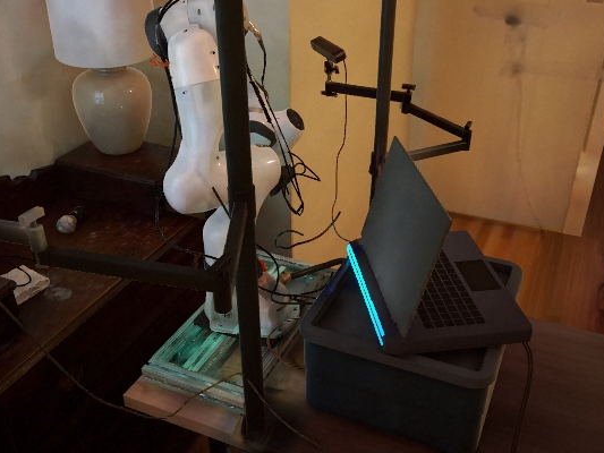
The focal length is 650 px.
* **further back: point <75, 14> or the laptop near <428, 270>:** point <75, 14>
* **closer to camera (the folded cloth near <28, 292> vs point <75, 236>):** the folded cloth near <28, 292>
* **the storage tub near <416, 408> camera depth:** 1.2 m
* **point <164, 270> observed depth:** 0.8 m
